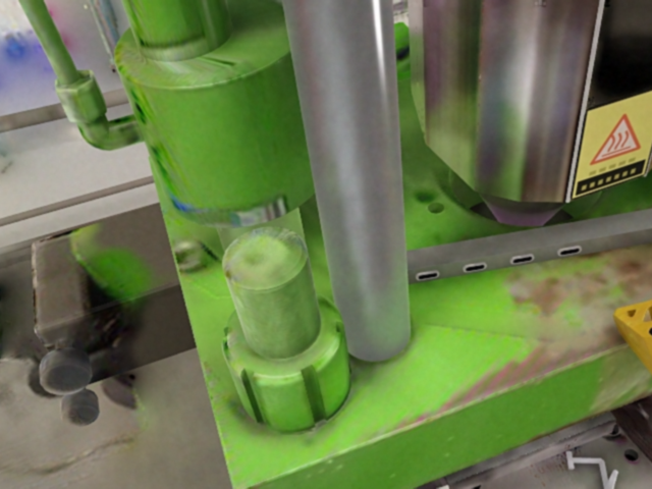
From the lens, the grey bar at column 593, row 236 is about 14.5 inches away.
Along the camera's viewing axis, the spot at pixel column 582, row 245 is 14.6 inches out.
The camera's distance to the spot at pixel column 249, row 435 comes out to 12.8 inches.
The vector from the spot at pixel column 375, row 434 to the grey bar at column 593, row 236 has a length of 6.3 inches.
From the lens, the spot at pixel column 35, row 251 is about 26.5 inches away.
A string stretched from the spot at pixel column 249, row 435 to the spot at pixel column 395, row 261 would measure 4.3 inches.
